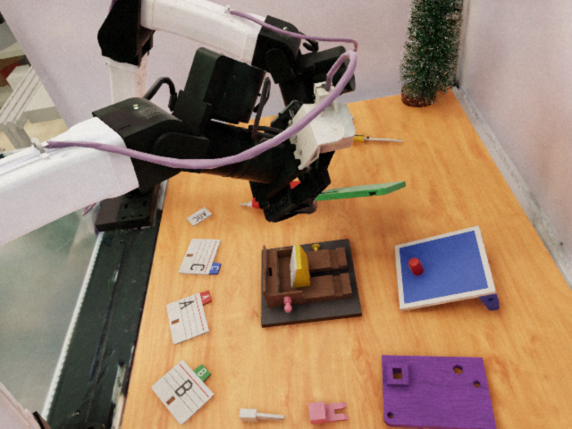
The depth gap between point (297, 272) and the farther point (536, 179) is 13 centimeters.
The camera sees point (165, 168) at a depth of 43 centimeters.
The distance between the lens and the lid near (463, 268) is 74 centimeters.
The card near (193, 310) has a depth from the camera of 81 centimeters.
